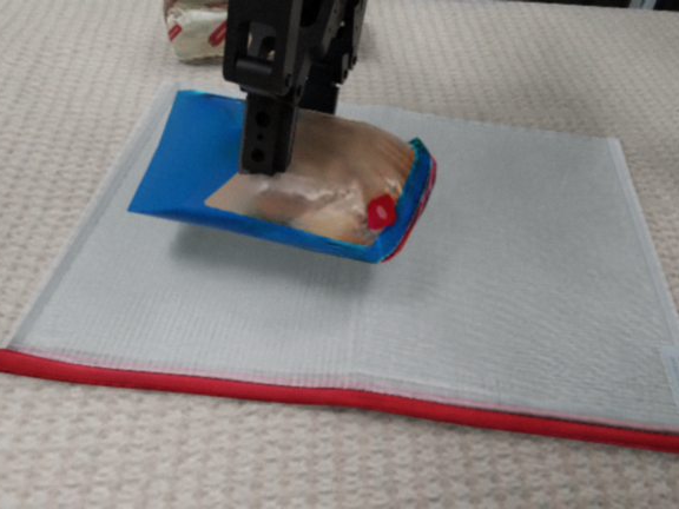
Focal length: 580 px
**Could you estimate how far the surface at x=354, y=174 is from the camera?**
10.3 inches.

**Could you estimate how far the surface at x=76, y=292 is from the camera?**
11.6 inches.

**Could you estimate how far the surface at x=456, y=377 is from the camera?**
10.6 inches.

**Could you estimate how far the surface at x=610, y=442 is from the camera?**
10.0 inches.

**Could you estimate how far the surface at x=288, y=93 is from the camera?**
9.5 inches.

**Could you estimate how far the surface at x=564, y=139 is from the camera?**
15.8 inches.

